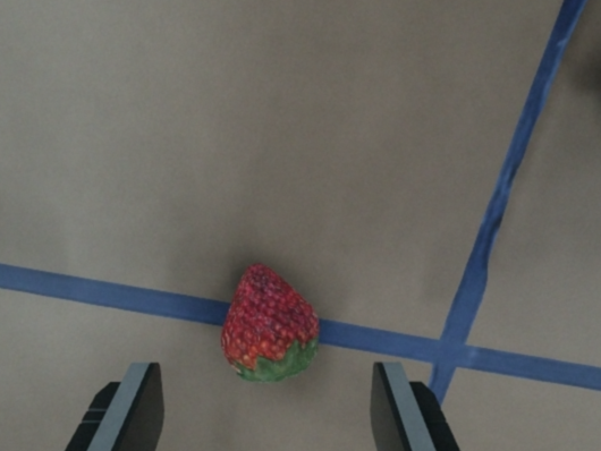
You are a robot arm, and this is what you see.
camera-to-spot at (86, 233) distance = 7 inches
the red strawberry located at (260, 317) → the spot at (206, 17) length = 4 inches
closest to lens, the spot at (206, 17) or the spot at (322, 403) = The spot at (206, 17)
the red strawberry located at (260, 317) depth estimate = 6 inches
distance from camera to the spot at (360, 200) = 7 inches
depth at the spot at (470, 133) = 6 inches
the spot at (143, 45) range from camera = 6 inches
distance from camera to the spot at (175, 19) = 6 inches
